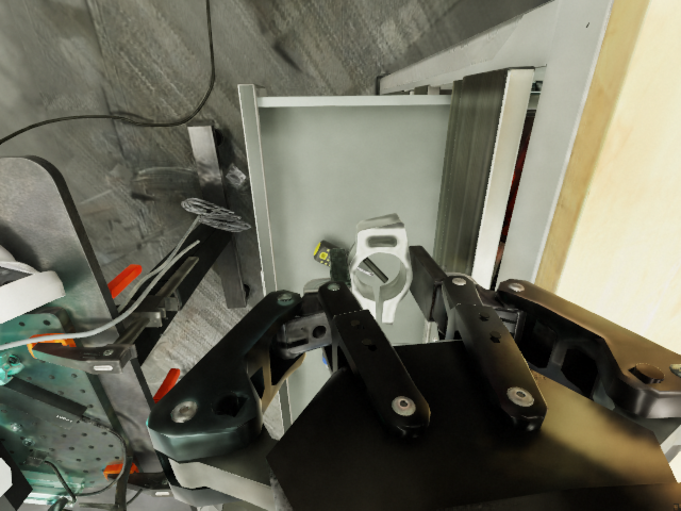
Q1. closest to cam between the point at column 101, row 464 and the silver round clamp at column 385, row 235?
A. the silver round clamp at column 385, row 235
B. the point at column 101, row 464
A1. A

Q2. closest to cam between the point at column 226, row 316 and the point at column 611, row 235?
A. the point at column 611, row 235
B. the point at column 226, row 316
A2. A

Q3. closest to cam between the point at column 385, row 390 and the point at column 665, row 295?
A. the point at column 665, row 295
B. the point at column 385, row 390
A3. B

Q4. closest to cam between the point at column 37, row 496 and the point at column 319, row 463?
A. the point at column 37, row 496
B. the point at column 319, row 463
A4. B

